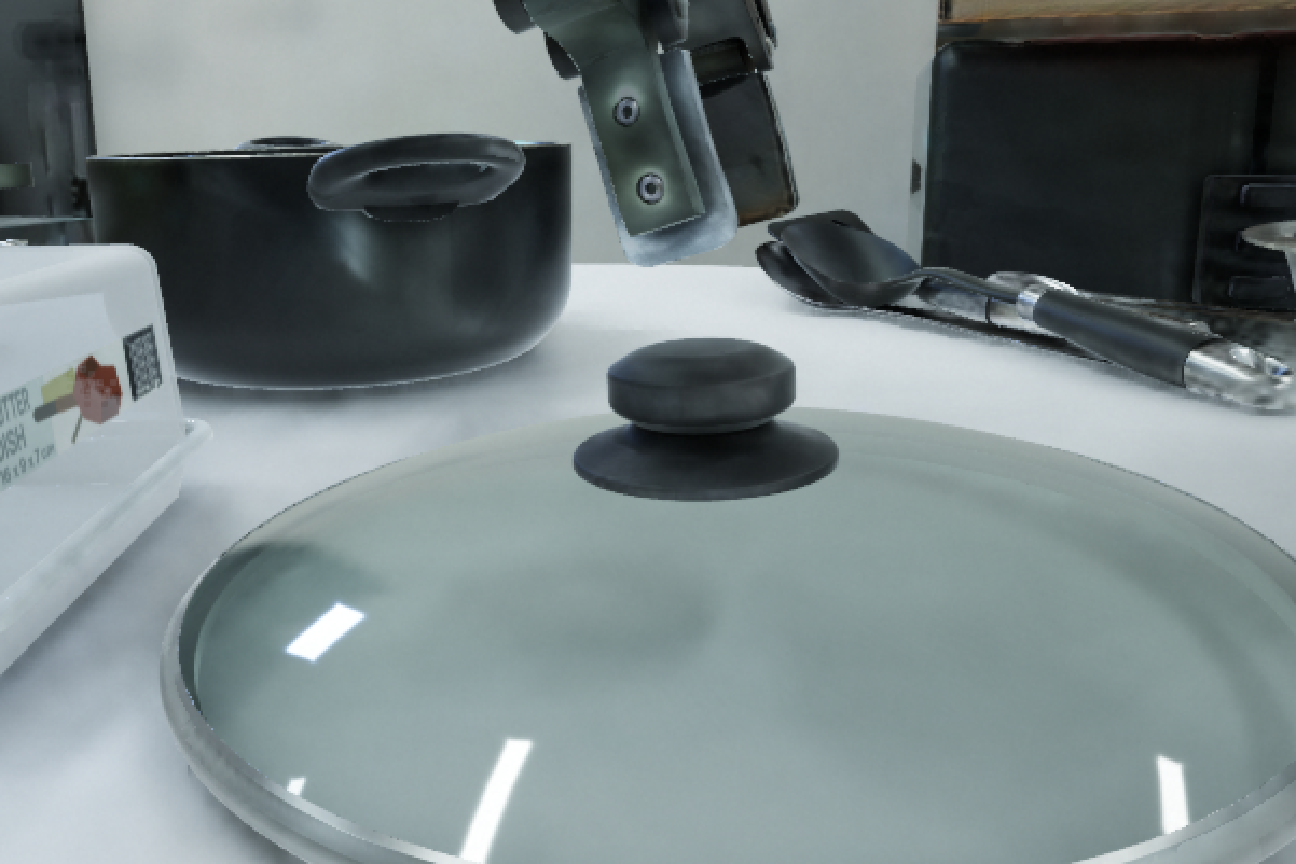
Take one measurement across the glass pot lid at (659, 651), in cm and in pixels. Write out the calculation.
Physical size ≈ 20.0 cm
Opposite edges: (269, 518), (1265, 858)
Apparent size = sqrt((1265 - 269)^2 + (858 - 518)^2) = 1052 px
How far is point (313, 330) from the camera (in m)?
0.43
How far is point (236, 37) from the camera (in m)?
1.91
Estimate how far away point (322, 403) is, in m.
0.43
